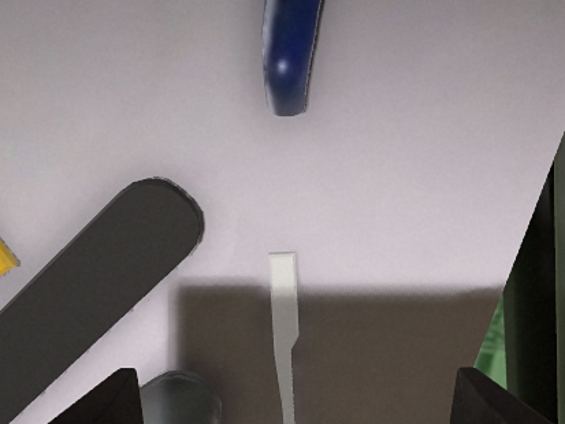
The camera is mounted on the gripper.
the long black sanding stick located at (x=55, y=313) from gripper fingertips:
7 cm
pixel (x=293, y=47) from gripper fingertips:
7 cm
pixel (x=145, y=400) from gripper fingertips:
7 cm
